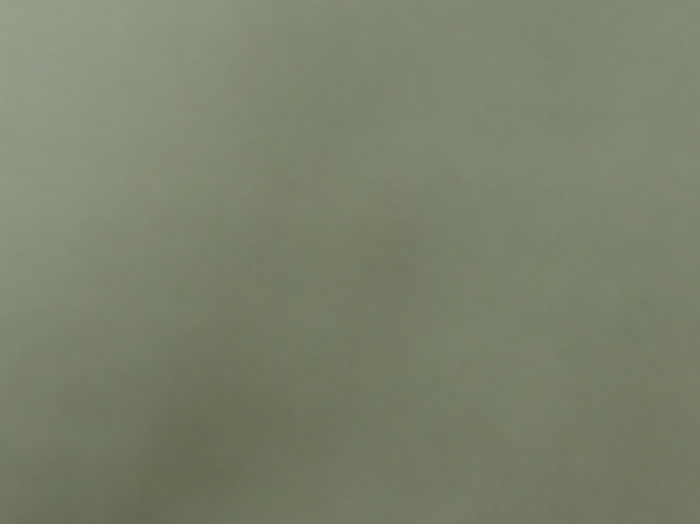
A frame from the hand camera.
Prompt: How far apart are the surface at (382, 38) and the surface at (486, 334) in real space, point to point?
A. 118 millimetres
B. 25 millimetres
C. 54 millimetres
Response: B

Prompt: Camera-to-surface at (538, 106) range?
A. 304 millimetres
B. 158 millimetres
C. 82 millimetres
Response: B

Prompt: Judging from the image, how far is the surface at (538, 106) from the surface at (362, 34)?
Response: 15 millimetres

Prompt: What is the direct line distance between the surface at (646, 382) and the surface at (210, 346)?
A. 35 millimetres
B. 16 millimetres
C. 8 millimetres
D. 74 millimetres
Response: A

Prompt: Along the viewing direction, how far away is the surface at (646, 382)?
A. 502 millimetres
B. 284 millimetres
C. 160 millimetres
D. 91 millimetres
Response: C

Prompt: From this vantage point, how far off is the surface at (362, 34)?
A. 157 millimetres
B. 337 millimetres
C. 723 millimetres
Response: A

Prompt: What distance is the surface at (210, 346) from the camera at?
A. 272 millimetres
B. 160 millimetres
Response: B

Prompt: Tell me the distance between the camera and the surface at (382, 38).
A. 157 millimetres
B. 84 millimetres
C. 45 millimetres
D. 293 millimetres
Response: A

